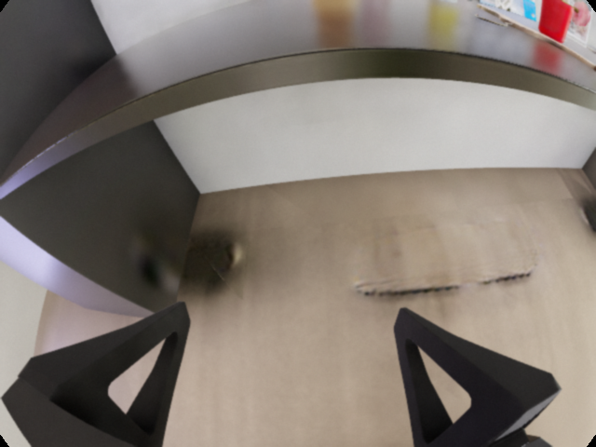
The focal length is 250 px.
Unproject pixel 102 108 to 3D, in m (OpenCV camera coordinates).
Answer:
(-0.183, -0.108, 0.168)

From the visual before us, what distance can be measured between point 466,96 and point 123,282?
4.233ft

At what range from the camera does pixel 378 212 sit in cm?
93.9

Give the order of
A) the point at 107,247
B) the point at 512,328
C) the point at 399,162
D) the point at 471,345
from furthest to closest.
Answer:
1. the point at 399,162
2. the point at 512,328
3. the point at 107,247
4. the point at 471,345

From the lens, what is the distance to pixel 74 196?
1.464 ft

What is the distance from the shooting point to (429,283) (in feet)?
2.471

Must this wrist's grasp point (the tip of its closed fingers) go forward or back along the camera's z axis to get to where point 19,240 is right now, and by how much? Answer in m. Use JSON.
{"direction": "forward", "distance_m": 0.208}

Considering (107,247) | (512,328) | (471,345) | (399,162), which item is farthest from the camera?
(399,162)

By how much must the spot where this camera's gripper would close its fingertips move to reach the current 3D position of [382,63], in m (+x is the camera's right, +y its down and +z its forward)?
(0.057, -0.146, 0.026)

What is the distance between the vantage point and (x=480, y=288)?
0.701 m

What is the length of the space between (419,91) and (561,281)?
0.966 m

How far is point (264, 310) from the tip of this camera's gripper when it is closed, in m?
0.746

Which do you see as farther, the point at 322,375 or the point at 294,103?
the point at 294,103

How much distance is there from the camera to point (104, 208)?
1.825ft

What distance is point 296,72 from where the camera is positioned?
0.142 m

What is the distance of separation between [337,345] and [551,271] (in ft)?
3.087

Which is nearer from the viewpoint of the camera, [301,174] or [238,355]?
[238,355]

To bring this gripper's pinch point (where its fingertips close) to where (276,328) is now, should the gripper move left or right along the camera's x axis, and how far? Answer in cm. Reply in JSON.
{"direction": "left", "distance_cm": 6.8}

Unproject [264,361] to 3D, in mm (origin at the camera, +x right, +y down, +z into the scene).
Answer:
(-104, 435, 705)

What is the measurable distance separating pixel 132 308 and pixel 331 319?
2.215 feet

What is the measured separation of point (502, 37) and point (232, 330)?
94.8 centimetres

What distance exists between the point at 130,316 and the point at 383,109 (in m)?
1.270

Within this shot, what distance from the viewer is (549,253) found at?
2.236 feet

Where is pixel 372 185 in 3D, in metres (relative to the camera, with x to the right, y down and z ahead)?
(0.314, -0.158, 1.015)

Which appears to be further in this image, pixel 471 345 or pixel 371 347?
pixel 371 347

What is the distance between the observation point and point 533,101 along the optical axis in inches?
24.53

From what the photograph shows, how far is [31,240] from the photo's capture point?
1.028 feet
